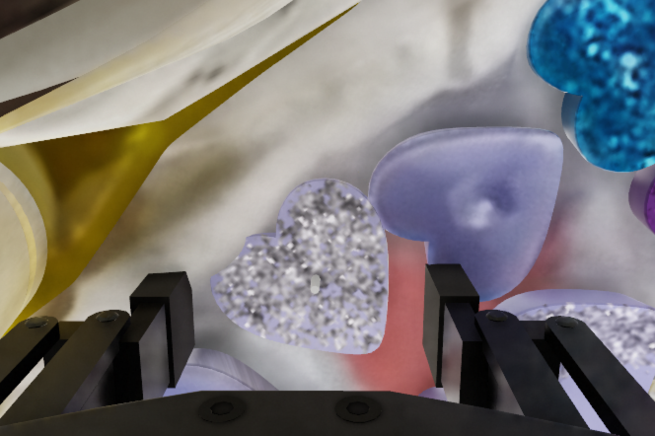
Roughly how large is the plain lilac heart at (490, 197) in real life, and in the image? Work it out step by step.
True size ≈ 3.4 cm
Edges: (408, 138), (545, 237)
Size in the image = √((545 − 408)² + (237 − 138)²) = 169 px
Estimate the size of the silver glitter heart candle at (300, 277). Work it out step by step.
True size ≈ 3.5 cm
Edges: (292, 345), (313, 179)
Size in the image = √((313 − 292)² + (345 − 179)²) = 167 px
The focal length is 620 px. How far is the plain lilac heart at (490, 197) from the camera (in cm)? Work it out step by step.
Distance from the camera = focal length × true size ÷ size in the image = 620 × 3.4 ÷ 169 = 12.5 cm
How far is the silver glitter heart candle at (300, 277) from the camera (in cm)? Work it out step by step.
Distance from the camera = focal length × true size ÷ size in the image = 620 × 3.5 ÷ 167 = 13.0 cm
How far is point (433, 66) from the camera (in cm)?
11.1
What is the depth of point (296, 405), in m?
0.07
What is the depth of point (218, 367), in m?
0.13
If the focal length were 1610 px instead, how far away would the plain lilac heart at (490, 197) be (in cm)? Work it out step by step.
Distance from the camera = focal length × true size ÷ size in the image = 1610 × 3.4 ÷ 169 = 32.4 cm
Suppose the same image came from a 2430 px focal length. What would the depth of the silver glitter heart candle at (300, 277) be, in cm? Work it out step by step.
Distance from the camera = focal length × true size ÷ size in the image = 2430 × 3.5 ÷ 167 = 50.9 cm
